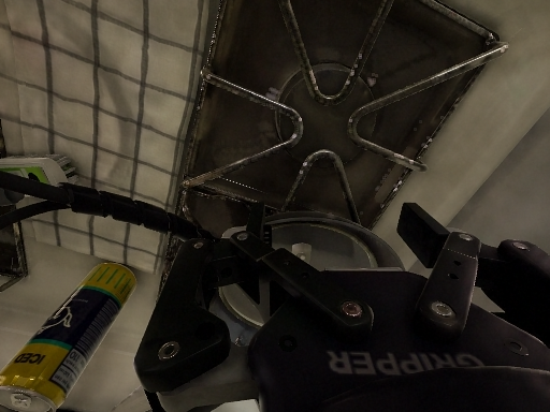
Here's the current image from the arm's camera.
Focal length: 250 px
Where along the depth axis is point [261, 195], counting from the camera? Roughly is fine. Reply in plain English.
Answer:
Point [261, 195] sits about 11 inches away.
ok so the grate at [490, 45] and the can at [103, 289], which one is further away from the camera in this shot
Reply in plain English.
Answer:
It would be the can.
Which is nearer to the camera, would you say: point [379, 214] or point [203, 377]? Reply in plain English.
Answer:
It's point [203, 377].
Estimate the distance from the camera to point [208, 241]. Roughly is fine. Reply in plain English.
Answer:
Approximately 4 inches.
What's the distance between the grate at [490, 45] and the can at [103, 289]? Roughly is fine. Reply in plain English.
Answer:
Around 17 inches.
